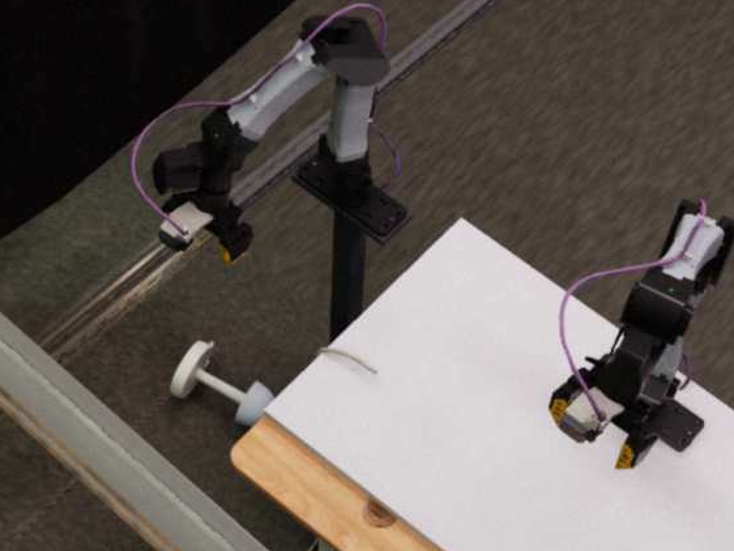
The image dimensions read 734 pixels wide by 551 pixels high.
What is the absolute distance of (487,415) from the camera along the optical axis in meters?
2.960

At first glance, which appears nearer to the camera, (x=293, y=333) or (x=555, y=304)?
(x=555, y=304)

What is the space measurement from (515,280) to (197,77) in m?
1.208

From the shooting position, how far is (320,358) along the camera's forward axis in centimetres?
300.8

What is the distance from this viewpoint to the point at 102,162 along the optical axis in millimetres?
3932

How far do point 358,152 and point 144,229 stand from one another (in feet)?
3.089

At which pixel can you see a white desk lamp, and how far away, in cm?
(203, 350), 357.0 cm

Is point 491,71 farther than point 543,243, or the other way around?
point 491,71

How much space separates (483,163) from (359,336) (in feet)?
3.410

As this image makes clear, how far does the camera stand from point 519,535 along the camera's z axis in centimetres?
284.6

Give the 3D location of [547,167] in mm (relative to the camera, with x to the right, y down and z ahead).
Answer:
(389, -232, 3981)

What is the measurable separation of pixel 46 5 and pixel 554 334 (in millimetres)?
1154

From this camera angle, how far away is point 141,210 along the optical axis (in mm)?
3881

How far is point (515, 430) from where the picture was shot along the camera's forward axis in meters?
2.948

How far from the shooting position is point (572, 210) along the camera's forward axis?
3.920 m

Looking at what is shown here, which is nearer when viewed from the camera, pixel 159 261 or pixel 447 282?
pixel 447 282

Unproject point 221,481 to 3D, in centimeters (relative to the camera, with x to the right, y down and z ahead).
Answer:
(-27.7, 39.2, 354.3)

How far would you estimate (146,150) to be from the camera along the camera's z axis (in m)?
3.968
